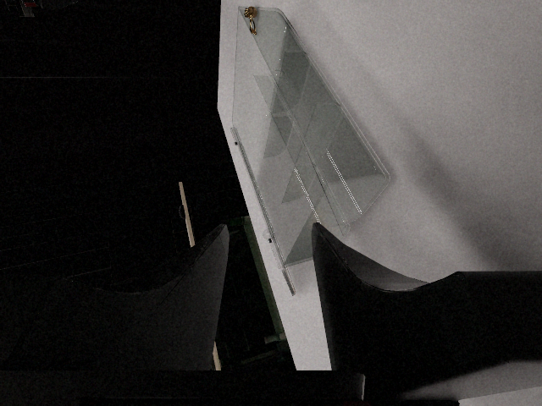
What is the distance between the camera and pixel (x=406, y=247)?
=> about 16.7 cm
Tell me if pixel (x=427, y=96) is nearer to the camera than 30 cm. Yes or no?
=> yes
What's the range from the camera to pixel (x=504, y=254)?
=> about 11.6 cm
